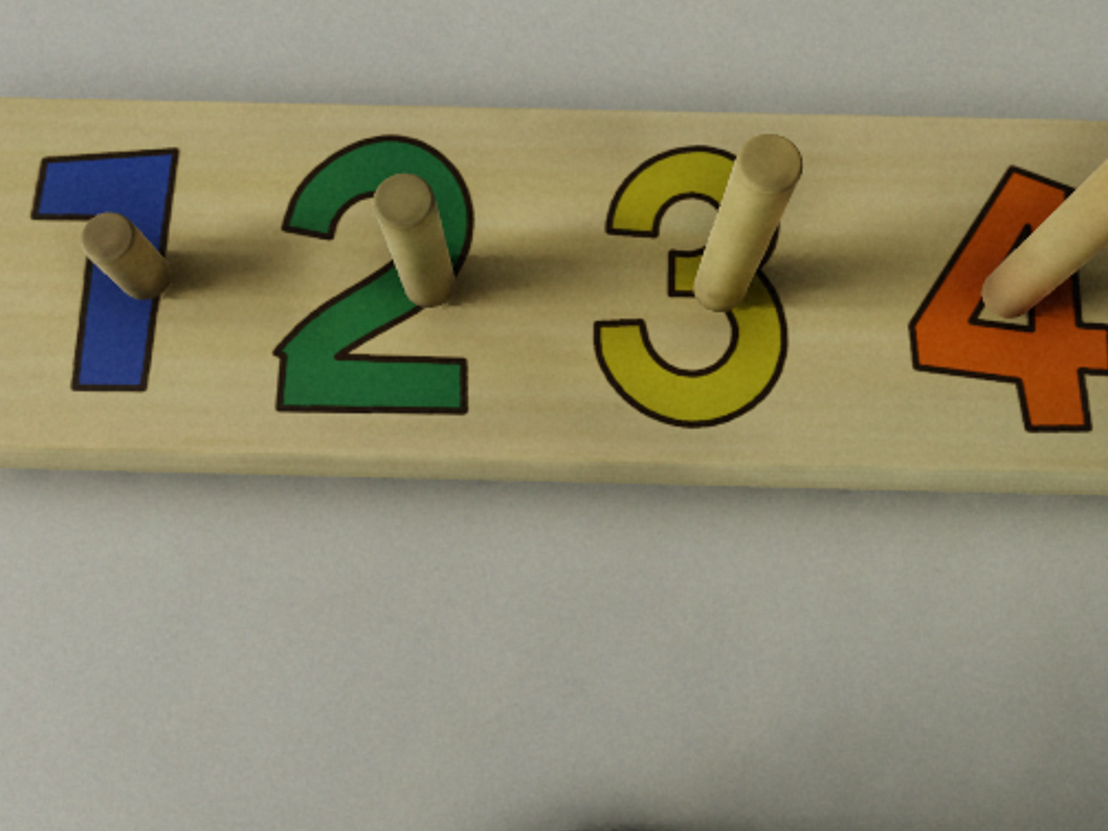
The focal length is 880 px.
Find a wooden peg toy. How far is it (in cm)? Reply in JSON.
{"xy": [610, 319], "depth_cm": 12.5}
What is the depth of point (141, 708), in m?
0.13
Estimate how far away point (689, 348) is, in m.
0.12
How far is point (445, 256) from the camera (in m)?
0.12
